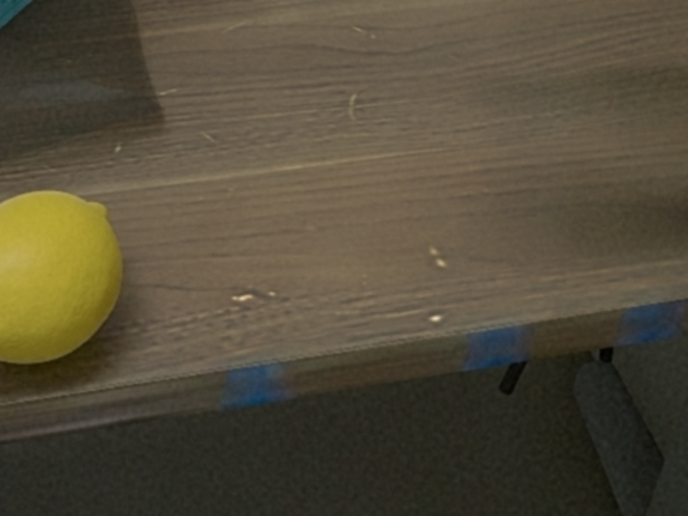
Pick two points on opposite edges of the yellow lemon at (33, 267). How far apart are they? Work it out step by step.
Real span: about 6.4 cm
Edge pixels: (33, 191), (33, 362)
Apparent span = 362 - 191 = 171 px
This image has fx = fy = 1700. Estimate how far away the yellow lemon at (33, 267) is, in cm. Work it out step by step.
Depth = focal length * real span / apparent span = 1700 * 6.4 / 171 = 63.6 cm
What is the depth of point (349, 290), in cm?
69.0
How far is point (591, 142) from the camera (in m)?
0.768
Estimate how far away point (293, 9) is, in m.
0.825
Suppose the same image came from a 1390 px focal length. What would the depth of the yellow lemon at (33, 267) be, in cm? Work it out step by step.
Depth = focal length * real span / apparent span = 1390 * 6.4 / 171 = 52.0 cm
